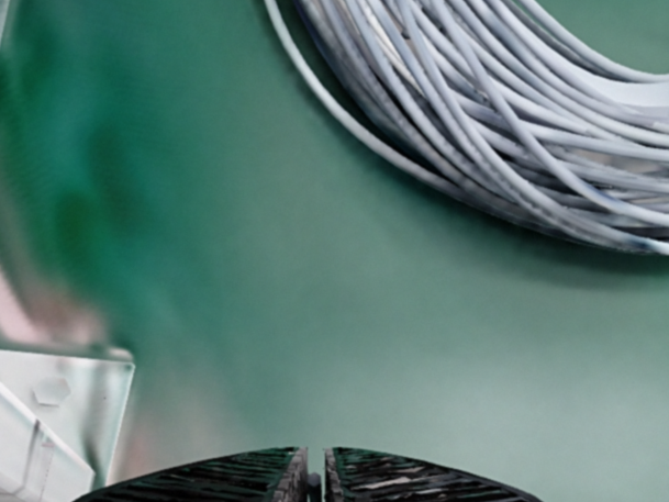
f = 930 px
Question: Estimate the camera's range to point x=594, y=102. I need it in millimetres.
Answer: 472 mm

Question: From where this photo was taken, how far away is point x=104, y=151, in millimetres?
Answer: 542 mm

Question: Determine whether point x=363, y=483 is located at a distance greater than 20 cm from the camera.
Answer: No

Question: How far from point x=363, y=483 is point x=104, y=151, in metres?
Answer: 0.45 m

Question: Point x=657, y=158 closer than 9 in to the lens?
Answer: No

